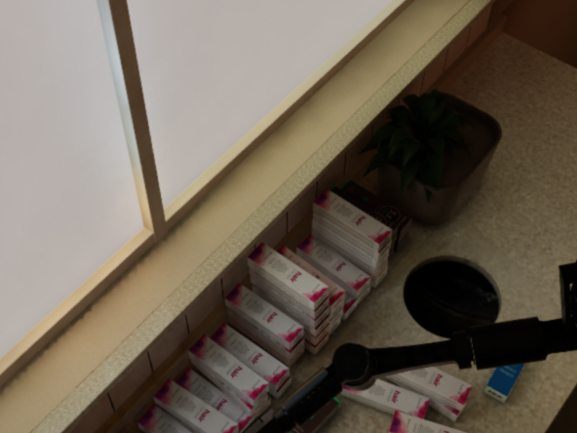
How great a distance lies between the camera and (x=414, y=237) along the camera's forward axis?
6.410 ft

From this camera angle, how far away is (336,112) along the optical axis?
1853 millimetres

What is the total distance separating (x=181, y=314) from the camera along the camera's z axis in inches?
61.90

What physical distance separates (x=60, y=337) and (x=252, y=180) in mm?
476

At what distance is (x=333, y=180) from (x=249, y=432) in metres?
0.743

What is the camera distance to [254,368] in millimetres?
1698

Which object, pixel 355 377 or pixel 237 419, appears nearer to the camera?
pixel 355 377

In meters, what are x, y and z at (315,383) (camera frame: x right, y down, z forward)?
(0.040, 0.251, 1.334)

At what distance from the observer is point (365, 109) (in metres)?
1.859

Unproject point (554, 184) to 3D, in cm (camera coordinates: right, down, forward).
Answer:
(61.1, -7.3, 204.4)

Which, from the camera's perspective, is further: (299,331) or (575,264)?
(299,331)

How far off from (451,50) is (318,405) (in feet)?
3.654

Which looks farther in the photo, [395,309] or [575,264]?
[395,309]

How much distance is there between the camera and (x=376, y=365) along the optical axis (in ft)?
4.491

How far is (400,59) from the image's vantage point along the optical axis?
1.949 meters

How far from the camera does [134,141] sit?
142.5 cm

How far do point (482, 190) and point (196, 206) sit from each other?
70.3 centimetres

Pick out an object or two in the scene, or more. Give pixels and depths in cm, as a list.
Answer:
- planter (436, 157): 181.2 cm
- blue box (503, 381): 171.8 cm
